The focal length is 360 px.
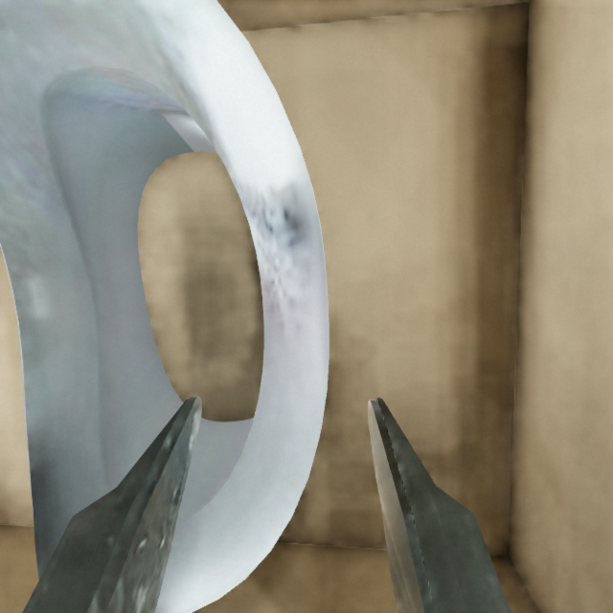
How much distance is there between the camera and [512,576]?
161 millimetres

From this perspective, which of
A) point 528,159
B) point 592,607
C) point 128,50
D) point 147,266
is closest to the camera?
point 128,50

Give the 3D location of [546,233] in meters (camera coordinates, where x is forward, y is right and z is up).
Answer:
(0.135, 0.090, 0.028)

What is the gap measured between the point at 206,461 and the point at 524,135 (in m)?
0.19

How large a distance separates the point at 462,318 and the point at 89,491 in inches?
6.16

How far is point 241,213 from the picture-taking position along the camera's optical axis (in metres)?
0.17

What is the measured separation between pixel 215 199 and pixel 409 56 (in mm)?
104

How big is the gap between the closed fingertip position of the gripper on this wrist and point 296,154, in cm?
7.1

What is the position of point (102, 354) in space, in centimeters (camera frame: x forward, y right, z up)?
(14.5, -8.2, -1.9)

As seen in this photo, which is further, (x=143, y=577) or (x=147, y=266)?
(x=147, y=266)

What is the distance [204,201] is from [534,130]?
0.468 ft

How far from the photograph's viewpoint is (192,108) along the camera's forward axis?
0.10 meters

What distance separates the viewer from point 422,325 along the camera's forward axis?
16.4 centimetres

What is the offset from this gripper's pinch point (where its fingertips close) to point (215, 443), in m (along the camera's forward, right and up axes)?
(0.067, -0.036, -0.037)

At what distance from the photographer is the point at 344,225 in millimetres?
164

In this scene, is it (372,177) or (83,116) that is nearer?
(83,116)

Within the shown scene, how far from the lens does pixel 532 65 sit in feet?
0.47

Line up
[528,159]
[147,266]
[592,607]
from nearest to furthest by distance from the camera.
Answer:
[592,607] → [528,159] → [147,266]

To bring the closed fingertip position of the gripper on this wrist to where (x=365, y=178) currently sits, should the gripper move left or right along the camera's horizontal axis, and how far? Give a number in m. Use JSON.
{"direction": "right", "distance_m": 0.032}

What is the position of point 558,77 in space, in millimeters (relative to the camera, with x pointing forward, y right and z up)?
(126, 89, 80)

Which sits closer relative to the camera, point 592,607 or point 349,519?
point 592,607

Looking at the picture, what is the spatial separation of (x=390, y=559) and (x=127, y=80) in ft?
0.47

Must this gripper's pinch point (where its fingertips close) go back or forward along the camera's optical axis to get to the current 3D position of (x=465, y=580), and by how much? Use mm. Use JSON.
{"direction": "back", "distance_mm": 42}

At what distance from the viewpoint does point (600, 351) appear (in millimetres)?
107

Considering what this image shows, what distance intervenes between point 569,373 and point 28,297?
0.621ft

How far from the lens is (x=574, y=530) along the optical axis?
0.12 meters

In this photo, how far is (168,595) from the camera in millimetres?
95
